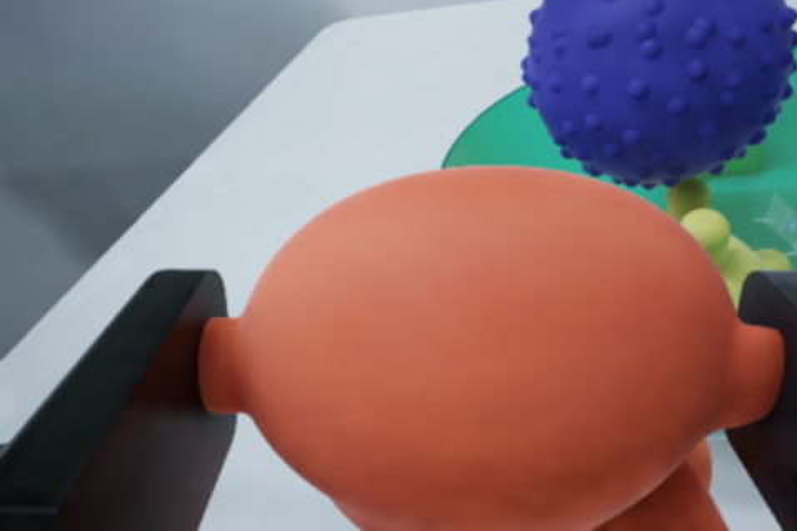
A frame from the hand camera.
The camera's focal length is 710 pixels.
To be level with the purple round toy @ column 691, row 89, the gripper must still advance one hundred nineteen millimetres.
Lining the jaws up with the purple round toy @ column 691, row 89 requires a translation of sixty-seven millimetres to the right and four millimetres up.
